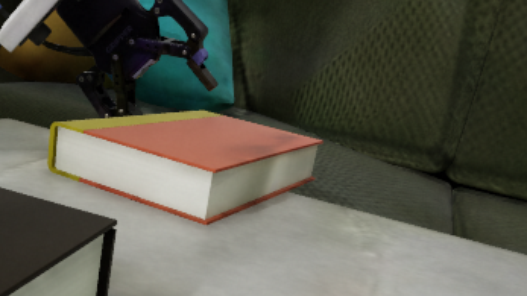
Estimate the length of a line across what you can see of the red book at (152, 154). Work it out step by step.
Physical size ≈ 23.1 cm
Opposite edges: (50, 129), (293, 189)
Size in the image = √((293 - 50)² + (189 - 129)²) = 250 px
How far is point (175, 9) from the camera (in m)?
0.587
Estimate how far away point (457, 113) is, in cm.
105.1
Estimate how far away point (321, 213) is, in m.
0.521
